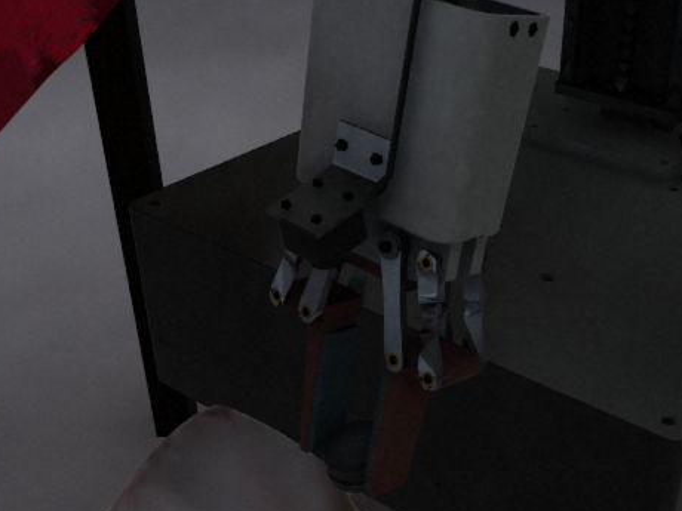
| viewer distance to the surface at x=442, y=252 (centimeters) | 38.2 |
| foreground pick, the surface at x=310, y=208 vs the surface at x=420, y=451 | surface at x=310, y=208 |
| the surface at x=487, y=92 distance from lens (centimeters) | 35.5 |
